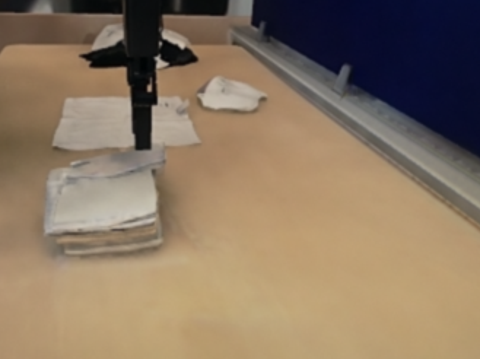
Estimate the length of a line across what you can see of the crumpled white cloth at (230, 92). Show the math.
Real span ≈ 19.1 cm
Endpoints: (197, 91), (266, 95)
Span in the image = sqrt((266 - 197)^2 + (95 - 91)^2) = 69 px
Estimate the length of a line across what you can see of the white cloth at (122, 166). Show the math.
Real span ≈ 15.0 cm
Endpoints: (67, 179), (166, 157)
Span in the image = sqrt((166 - 67)^2 + (179 - 157)^2) = 101 px
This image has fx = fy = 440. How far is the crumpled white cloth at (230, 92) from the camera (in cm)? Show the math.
Depth = focal length * real span / span in the image = 440 * 19.1 / 69 = 121.8 cm
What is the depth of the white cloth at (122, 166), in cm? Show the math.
Depth = focal length * real span / span in the image = 440 * 15.0 / 101 = 65.3 cm
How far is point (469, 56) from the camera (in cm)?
72.0
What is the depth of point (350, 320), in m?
0.51
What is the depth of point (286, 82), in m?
1.36
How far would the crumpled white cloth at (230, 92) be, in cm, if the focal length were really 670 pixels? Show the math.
Depth = focal length * real span / span in the image = 670 * 19.1 / 69 = 185.5 cm
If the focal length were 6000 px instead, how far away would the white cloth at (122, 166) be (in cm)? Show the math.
Depth = focal length * real span / span in the image = 6000 * 15.0 / 101 = 891.1 cm
